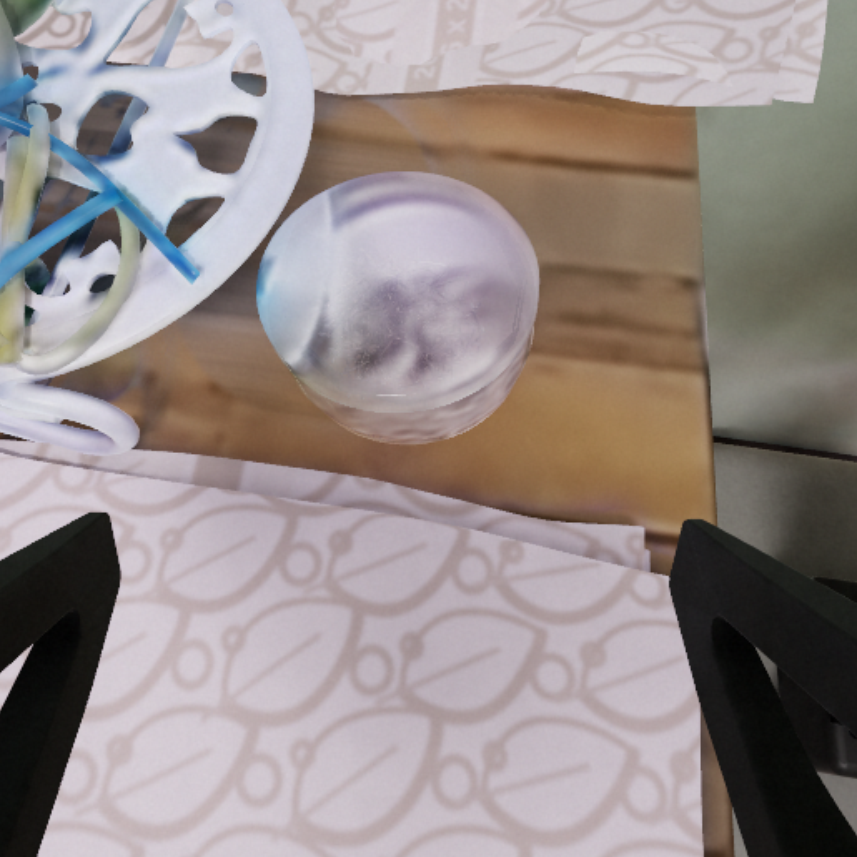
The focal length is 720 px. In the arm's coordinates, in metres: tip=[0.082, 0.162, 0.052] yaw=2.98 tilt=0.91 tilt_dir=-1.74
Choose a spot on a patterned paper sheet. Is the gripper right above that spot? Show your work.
Patterned paper sheet: pixel (508, 525)
Going straight down, the gripper lands at: (389, 623)
Error right in the picture ≈ 0.042 m
Error up in the picture ≈ 0.033 m
Picture right, in the arm's axes = (cos(yaw), sin(yaw)) = (cos(2.98), sin(2.98)) = (-0.987, 0.161)
Picture up, in the arm's axes = (-sin(yaw), cos(yaw)) = (-0.161, -0.987)
Move = error right · picture right + error up · picture up = 0.042 · (-0.987, 0.161) + 0.033 · (-0.161, -0.987) = (-0.047, -0.026) m
Goal = tip + move = (0.082, 0.162) + (-0.047, -0.026) = (0.035, 0.136) m
Length of the move = √((-0.047)² + (-0.026)²) = 0.054 m
Lined up (within 0.02 m)? 0.054 ≥ 0.02, so no
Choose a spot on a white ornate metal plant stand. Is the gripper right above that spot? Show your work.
White ornate metal plant stand: pixel (140, 173)
Going straight down, the gripper lands at: (389, 623)
Error right in the picture ≈ -0.087 m
Error up in the picture ≈ 0.140 m
Picture right, in the arm's axes = (cos(yaw), sin(yaw)) = (cos(2.98), sin(2.98)) = (-0.987, 0.161)
Picture up, in the arm's axes = (-sin(yaw), cos(yaw)) = (-0.161, -0.987)
Move = error right · picture right + error up · picture up = -0.087 · (-0.987, 0.161) + 0.140 · (-0.161, -0.987) = (0.063, -0.152) m
Goal = tip + move = (0.082, 0.162) + (0.063, -0.152) = (0.145, 0.010) m
Length of the move = √(0.063² + (-0.152)²) = 0.165 m
Lined up (within 0.02 m)? 0.165 ≥ 0.02, so no
